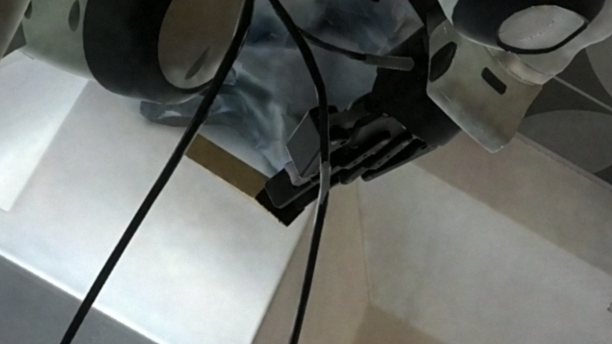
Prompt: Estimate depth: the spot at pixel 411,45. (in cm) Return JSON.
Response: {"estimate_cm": 217}

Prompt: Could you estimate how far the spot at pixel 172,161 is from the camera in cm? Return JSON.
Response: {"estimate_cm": 166}

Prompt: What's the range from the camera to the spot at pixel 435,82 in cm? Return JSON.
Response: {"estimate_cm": 210}

